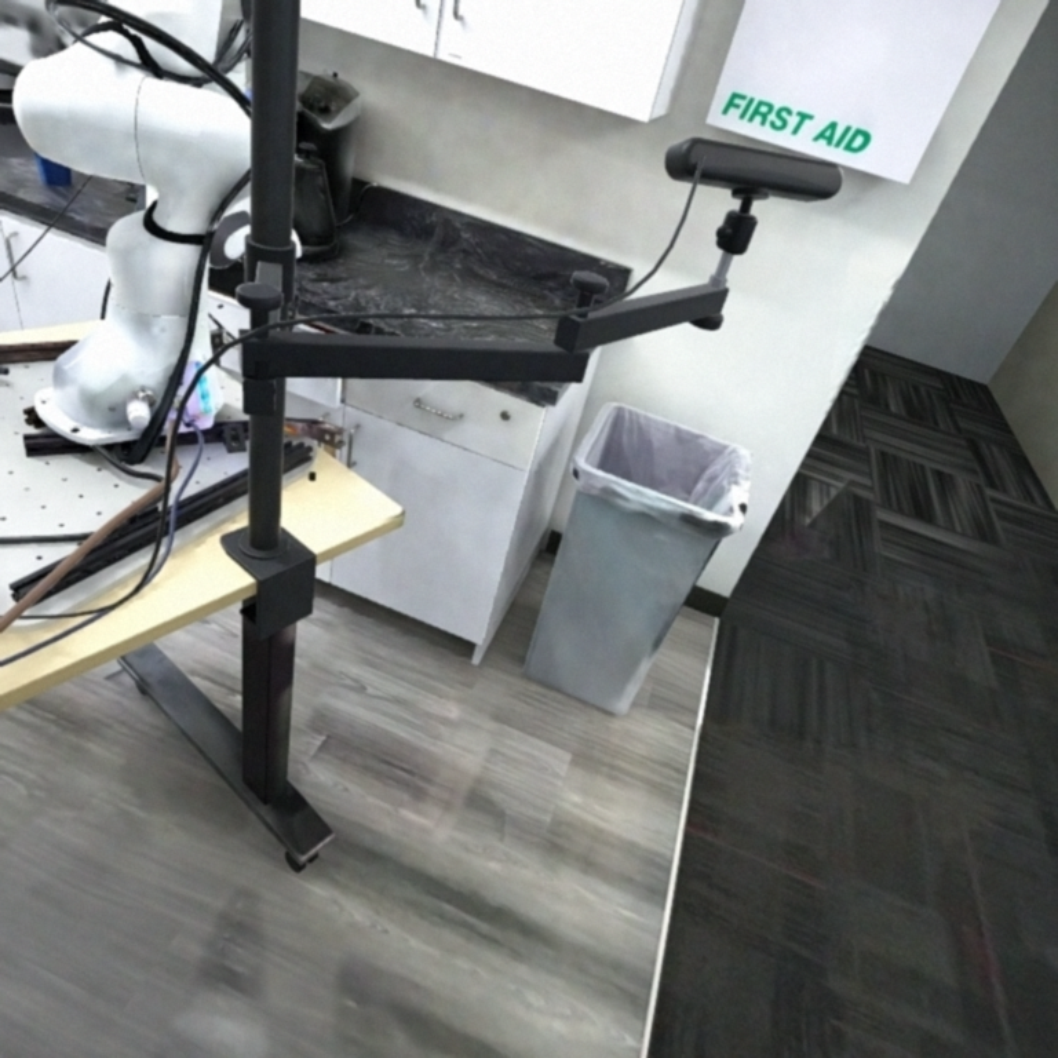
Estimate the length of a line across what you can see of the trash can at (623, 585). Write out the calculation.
Physical size ≈ 76.7 cm
Endpoints: (582, 700), (681, 424)
Size in the image = √((681 - 582)² + (700 - 424)²) = 293 px
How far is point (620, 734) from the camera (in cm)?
188.7
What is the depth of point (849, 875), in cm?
171.0
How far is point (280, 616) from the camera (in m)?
0.864
